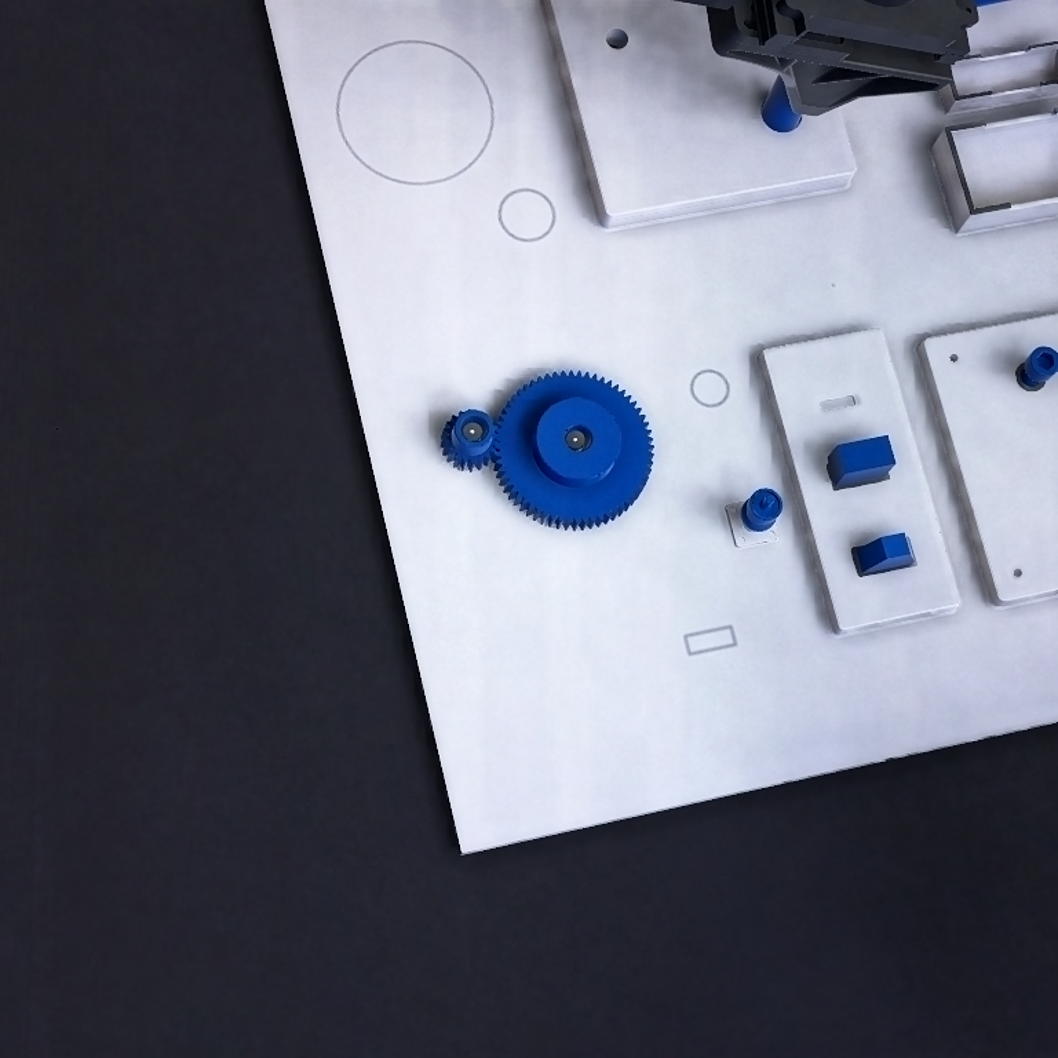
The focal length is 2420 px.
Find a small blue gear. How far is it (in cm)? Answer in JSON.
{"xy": [473, 455], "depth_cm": 92.4}
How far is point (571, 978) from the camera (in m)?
0.892
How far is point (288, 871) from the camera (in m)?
0.890
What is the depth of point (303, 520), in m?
0.927
